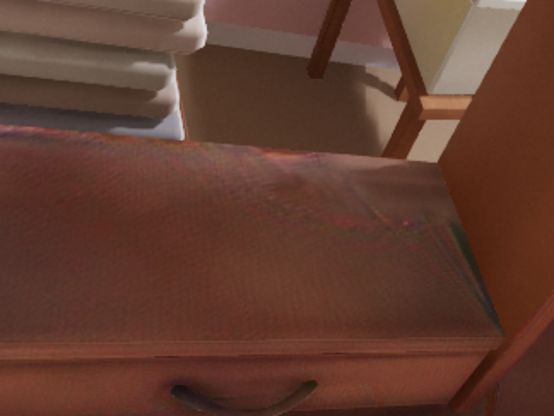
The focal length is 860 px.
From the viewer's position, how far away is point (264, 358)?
1.348 ft

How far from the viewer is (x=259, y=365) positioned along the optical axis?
16.33 inches

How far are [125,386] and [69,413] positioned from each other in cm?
3.3

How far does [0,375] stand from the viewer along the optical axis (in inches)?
15.00

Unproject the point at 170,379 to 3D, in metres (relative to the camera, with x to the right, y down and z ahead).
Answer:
(-0.050, 0.081, 0.409)

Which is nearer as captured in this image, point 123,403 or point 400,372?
point 123,403

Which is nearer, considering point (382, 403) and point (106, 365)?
point (106, 365)

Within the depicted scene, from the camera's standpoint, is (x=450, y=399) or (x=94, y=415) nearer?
(x=94, y=415)

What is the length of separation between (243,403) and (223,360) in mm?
46

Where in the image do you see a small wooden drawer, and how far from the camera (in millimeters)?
[272,375], 425 millimeters

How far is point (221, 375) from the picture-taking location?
41.5 centimetres

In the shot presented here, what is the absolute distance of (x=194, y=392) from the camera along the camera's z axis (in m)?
0.414

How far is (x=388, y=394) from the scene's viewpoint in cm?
46.4

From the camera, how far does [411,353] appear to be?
434 mm

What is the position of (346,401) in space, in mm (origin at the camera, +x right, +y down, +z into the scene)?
(37, 105, 461)

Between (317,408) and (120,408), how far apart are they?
105mm

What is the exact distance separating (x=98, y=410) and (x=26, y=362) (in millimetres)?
55

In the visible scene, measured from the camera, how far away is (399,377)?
0.451 metres
